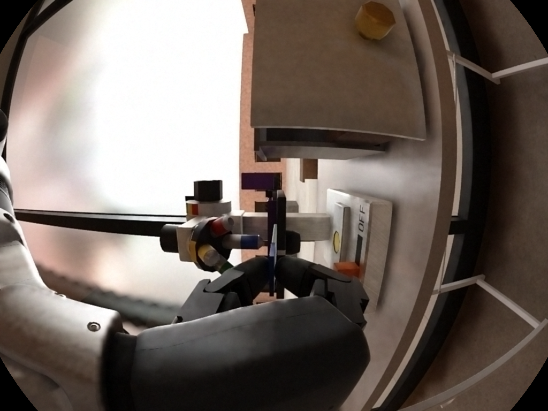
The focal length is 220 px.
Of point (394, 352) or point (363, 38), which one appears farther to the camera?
point (394, 352)

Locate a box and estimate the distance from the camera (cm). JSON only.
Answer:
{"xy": [347, 70], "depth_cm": 9.7}

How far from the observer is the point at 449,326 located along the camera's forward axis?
0.651m

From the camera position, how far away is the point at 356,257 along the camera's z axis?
0.589 ft

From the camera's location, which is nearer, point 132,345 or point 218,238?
point 132,345

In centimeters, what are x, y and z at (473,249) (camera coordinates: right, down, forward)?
(78.6, 17.4, 58.0)

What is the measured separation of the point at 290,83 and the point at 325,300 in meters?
0.103

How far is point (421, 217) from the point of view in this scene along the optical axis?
4.68 inches

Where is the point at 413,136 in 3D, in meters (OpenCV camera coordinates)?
(0.080, -0.039, 0.101)

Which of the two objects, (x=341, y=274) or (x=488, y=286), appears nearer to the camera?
(x=341, y=274)

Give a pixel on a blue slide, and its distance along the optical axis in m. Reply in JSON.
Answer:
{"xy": [272, 272], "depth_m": 0.143}

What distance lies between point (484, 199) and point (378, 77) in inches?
34.19

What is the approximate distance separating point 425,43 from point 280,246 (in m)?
0.200

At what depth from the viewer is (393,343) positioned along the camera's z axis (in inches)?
5.14

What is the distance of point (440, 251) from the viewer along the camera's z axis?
108 millimetres

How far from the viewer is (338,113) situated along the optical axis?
0.330ft

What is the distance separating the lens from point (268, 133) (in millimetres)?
272

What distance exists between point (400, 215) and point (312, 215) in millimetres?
145

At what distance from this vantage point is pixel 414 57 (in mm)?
94
